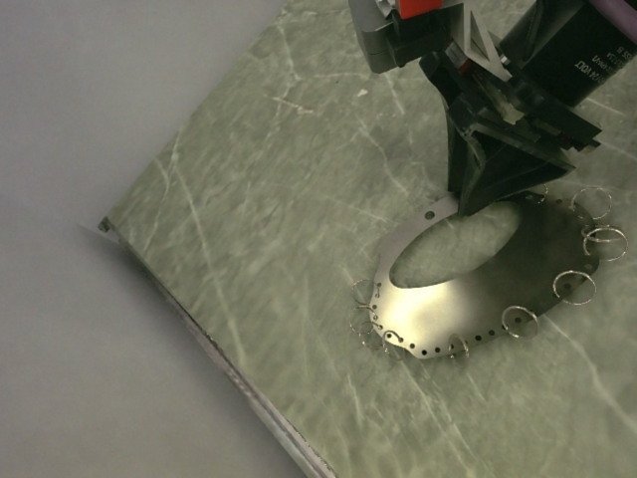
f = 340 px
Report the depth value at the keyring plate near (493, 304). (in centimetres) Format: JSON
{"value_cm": 24.2}

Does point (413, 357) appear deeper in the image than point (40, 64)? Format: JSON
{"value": false}

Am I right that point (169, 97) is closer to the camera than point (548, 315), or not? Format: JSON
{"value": false}

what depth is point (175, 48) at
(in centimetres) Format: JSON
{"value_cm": 50.4}

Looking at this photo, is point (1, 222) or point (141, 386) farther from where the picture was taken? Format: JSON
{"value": "point (1, 222)"}

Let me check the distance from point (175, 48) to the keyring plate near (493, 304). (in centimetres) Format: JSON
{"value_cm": 53.6}

